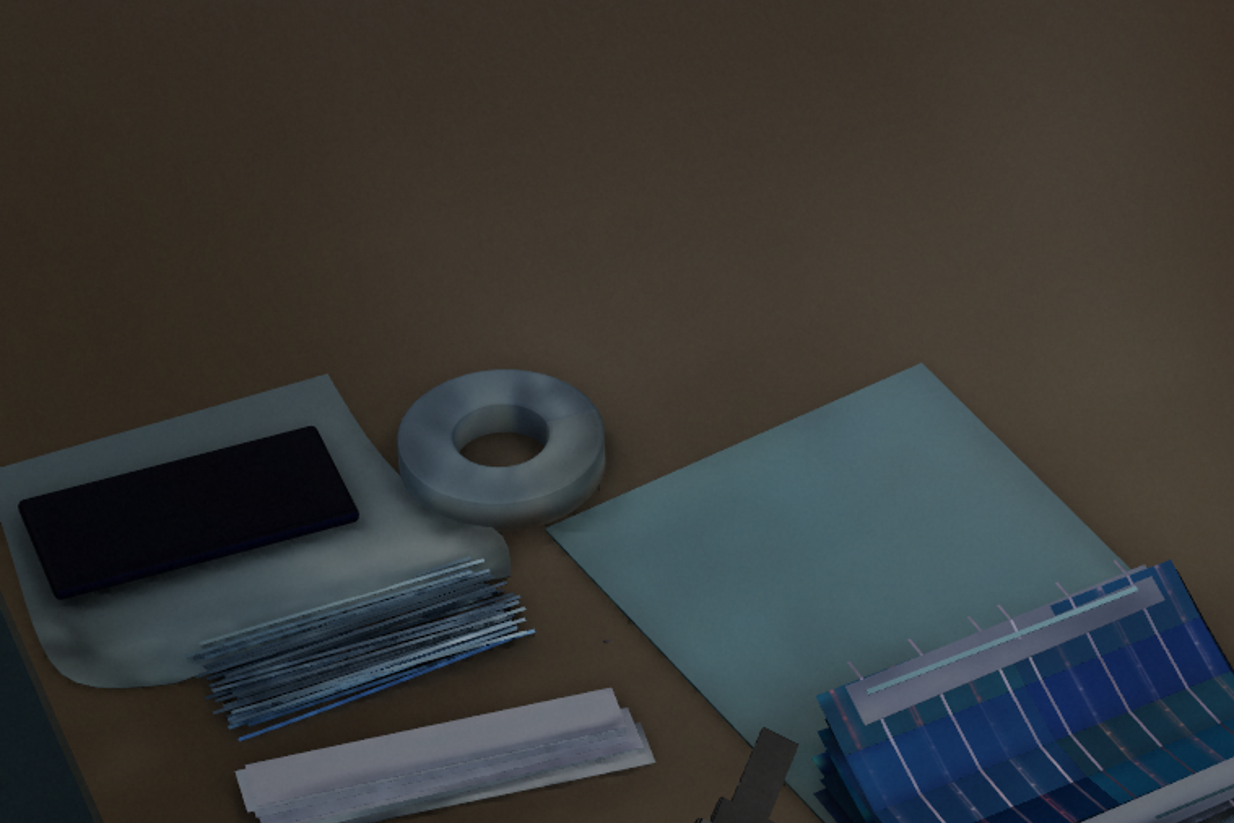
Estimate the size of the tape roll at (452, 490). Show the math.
Physical size ≈ 11.7 cm
Opposite edges: (396, 450), (604, 450)
Size in pixels = 604 - 396 = 208 px
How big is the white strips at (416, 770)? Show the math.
Physical size ≈ 21.3 cm
Opposite edges: (245, 807), (640, 723)
Size in pixels = √((640 - 245)² + (807 - 723)²) = 404 px
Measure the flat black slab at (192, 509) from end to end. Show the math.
Physical size ≈ 17.4 cm
Opposite edges: (35, 551), (339, 471)
Size in pixels = √((339 - 35)² + (551 - 471)²) = 314 px
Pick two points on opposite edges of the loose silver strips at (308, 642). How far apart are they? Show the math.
Physical size ≈ 17.7 cm
Opposite edges: (197, 676), (507, 582)
Size in pixels = √((507 - 197)² + (676 - 582)²) = 324 px
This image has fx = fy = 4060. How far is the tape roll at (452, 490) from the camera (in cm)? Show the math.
Depth = focal length × physical size / size in pixels = 4060 × 11.7 / 208 = 228.4 cm
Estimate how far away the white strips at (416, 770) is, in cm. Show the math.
Depth = focal length × physical size / size in pixels = 4060 × 21.3 / 404 = 214.1 cm
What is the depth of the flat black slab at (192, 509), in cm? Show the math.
Depth = focal length × physical size / size in pixels = 4060 × 17.4 / 314 = 225.0 cm
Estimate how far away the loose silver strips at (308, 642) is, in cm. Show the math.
Depth = focal length × physical size / size in pixels = 4060 × 17.7 / 324 = 221.8 cm
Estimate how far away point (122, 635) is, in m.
2.201
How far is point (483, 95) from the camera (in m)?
2.571
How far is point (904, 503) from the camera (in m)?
2.287
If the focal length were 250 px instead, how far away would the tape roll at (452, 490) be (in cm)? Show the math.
Depth = focal length × physical size / size in pixels = 250 × 11.7 / 208 = 14.1 cm
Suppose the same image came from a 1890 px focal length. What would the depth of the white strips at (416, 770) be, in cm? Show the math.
Depth = focal length × physical size / size in pixels = 1890 × 21.3 / 404 = 99.6 cm
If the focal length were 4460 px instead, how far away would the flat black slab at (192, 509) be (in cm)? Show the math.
Depth = focal length × physical size / size in pixels = 4460 × 17.4 / 314 = 247.1 cm
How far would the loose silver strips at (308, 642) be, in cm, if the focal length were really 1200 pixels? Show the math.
Depth = focal length × physical size / size in pixels = 1200 × 17.7 / 324 = 65.6 cm
